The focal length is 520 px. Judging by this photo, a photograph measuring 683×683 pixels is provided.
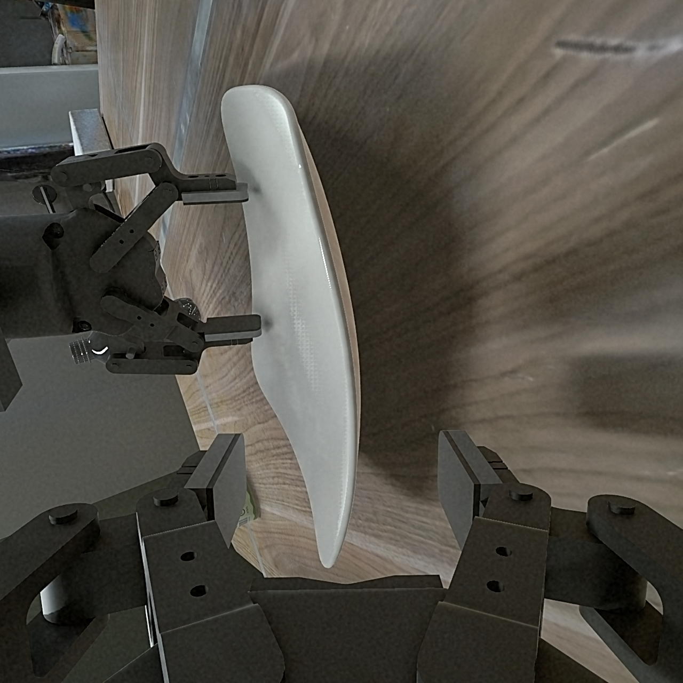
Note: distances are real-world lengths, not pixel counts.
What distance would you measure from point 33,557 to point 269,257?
26.9 cm

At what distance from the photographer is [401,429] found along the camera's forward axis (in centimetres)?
25.9

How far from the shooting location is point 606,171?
0.427 ft

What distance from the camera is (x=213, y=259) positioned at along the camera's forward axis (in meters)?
0.477

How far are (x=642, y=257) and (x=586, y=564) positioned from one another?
0.075 m

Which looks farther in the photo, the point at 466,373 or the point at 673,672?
the point at 466,373

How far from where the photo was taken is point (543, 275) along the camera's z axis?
156 mm

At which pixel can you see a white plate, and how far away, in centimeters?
[300, 375], 32.9 centimeters

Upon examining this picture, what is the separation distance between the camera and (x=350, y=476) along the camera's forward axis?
197 millimetres

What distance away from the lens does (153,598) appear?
71mm

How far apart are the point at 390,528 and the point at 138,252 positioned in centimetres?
22.3

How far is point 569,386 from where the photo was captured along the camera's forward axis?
0.524 feet

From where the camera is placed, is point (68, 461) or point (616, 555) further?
point (68, 461)

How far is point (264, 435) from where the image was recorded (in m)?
0.496

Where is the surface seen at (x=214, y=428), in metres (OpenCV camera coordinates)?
(-0.178, 0.122, 0.726)

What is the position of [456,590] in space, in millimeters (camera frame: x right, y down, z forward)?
(16, 35, 72)

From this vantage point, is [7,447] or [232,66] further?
[7,447]

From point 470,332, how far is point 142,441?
6.201 ft
